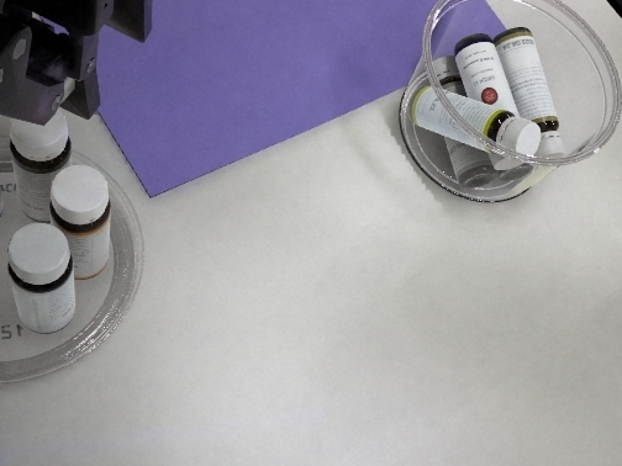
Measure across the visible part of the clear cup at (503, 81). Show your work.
Actual size ≈ 12.4 cm
Edges: (402, 138), (594, 31)
Apparent size = sqrt((594 - 402)^2 + (138 - 31)^2) = 220 px
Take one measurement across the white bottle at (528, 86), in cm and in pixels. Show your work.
Actual size ≈ 6.3 cm
Edges: (509, 29), (543, 131)
Apparent size = sqrt((543 - 509)^2 + (131 - 29)^2) = 108 px
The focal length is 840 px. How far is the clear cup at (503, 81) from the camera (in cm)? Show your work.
Distance = focal length * actual size / apparent size = 840 * 12.4 / 220 = 47.3 cm
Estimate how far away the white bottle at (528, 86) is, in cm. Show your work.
Distance = focal length * actual size / apparent size = 840 * 6.3 / 108 = 49.0 cm
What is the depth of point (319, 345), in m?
0.423
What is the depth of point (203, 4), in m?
0.483
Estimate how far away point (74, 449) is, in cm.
36.8
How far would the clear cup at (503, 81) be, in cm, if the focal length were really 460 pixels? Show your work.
Distance = focal length * actual size / apparent size = 460 * 12.4 / 220 = 25.9 cm
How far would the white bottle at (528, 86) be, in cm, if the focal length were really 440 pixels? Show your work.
Distance = focal length * actual size / apparent size = 440 * 6.3 / 108 = 25.7 cm
